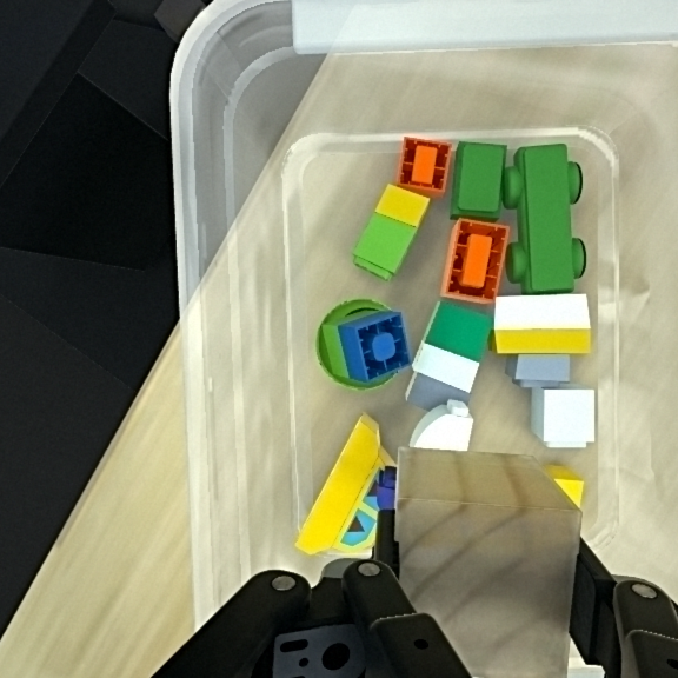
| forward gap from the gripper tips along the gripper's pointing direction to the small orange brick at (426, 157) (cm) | 17.9 |
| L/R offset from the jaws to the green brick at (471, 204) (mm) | right by 27 |
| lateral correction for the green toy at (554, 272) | right |
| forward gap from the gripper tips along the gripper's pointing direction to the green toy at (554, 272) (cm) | 16.3 |
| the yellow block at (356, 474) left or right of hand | left |
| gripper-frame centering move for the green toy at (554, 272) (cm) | right by 7.9; up by 9.5 |
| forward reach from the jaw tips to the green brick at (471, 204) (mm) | 174 |
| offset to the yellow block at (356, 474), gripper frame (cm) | left by 4.8; down by 3.8; forward by 16.3 |
